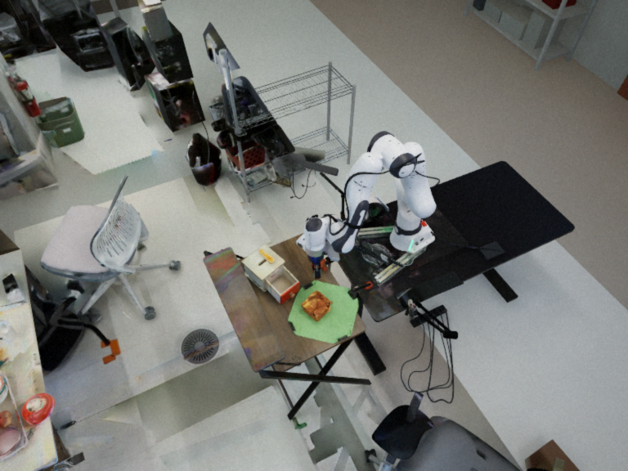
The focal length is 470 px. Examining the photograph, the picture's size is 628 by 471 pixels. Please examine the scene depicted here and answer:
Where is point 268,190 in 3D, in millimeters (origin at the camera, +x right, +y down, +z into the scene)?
(-352, -345, 3611)

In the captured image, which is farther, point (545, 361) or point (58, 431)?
point (545, 361)

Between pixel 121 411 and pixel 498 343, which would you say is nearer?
pixel 121 411

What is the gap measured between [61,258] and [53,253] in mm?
65

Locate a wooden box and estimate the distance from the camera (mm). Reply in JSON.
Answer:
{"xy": [254, 264], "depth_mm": 2191}

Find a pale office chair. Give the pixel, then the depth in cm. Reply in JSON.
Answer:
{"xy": [109, 255], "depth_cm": 252.4}

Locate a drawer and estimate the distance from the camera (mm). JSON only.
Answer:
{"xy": [289, 283], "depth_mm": 2242}

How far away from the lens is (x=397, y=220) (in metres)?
2.19

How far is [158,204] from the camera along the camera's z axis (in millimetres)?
3520

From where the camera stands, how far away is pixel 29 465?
6.070 feet

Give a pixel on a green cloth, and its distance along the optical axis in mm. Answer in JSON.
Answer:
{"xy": [346, 302], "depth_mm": 2189}

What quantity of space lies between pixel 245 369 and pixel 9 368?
1172 millimetres

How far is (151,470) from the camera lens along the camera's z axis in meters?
2.39

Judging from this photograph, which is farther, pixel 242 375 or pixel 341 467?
pixel 242 375

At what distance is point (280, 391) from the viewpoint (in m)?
2.65

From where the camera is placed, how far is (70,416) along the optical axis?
8.377ft

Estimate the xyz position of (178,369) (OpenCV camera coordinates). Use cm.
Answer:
(-79.1, 78.1, 272.3)

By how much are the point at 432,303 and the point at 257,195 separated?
1524 mm

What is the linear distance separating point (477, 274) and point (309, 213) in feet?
4.93

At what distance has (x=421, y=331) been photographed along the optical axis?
288.2cm

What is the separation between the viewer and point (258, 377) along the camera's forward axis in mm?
2696
